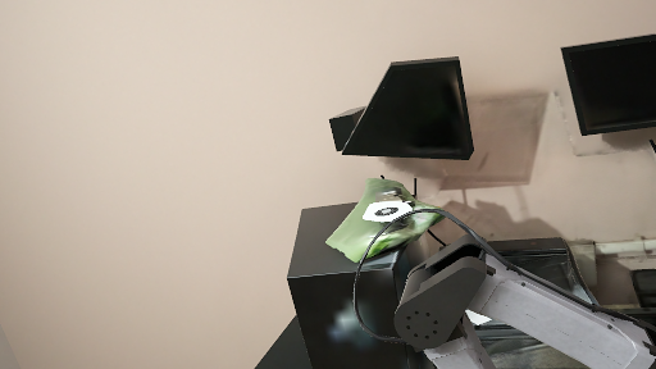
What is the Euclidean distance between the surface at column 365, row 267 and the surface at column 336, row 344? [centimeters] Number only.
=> 15.4
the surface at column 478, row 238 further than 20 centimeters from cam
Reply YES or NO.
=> YES
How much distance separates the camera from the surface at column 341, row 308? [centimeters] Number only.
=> 72.8
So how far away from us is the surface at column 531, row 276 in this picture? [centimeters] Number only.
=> 48.2
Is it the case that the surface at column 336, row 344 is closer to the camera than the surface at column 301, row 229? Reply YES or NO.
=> YES
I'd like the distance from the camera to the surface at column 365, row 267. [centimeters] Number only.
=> 70.5
